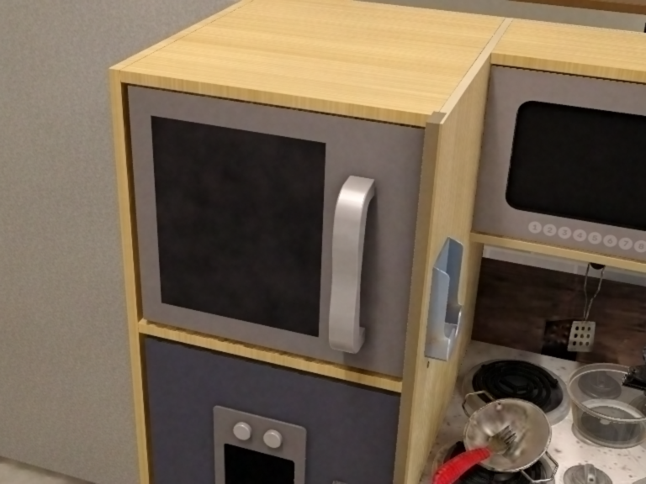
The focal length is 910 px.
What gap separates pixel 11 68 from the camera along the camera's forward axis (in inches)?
56.57

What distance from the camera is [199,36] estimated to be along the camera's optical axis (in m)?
0.952

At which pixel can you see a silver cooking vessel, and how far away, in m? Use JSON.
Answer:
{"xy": [528, 417], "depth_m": 1.036}

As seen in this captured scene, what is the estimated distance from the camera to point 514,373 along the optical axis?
3.866ft

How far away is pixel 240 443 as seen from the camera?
0.991m

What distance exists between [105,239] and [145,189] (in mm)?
665

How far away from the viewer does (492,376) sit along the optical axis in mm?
1182

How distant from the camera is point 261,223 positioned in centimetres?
86.2

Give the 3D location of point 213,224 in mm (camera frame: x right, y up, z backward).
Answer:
(-106, 17, -881)

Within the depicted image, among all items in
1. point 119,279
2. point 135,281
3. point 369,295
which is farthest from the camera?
point 119,279

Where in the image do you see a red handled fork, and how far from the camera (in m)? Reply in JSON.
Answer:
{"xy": [451, 469], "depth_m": 0.969}

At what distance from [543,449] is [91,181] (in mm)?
857

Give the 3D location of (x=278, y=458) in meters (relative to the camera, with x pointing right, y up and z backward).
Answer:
(-0.051, -0.251, -1.052)

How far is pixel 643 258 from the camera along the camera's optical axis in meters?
0.980

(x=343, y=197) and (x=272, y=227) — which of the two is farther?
(x=272, y=227)

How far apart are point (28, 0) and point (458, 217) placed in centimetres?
80.7

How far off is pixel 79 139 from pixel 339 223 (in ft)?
2.606

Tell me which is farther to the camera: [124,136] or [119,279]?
[119,279]

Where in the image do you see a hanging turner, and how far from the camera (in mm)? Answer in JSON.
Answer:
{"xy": [589, 348], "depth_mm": 1146}

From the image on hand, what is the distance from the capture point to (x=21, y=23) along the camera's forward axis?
1395 mm
